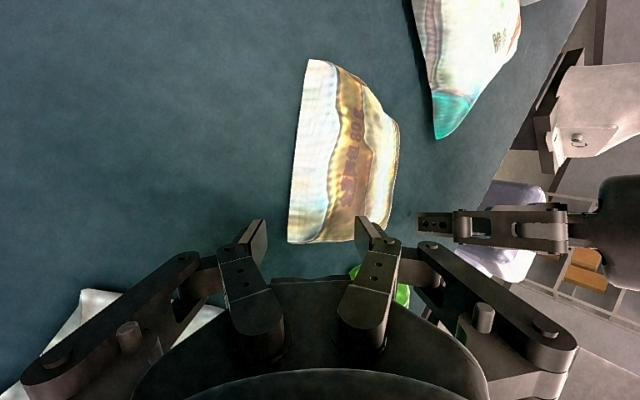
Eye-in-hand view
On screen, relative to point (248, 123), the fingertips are lower.
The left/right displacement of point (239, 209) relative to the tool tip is 53 millimeters left.
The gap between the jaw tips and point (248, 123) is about 87 millimeters.
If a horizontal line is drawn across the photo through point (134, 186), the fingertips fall below it.
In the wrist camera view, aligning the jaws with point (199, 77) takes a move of 66 millimeters left and 98 millimeters up.
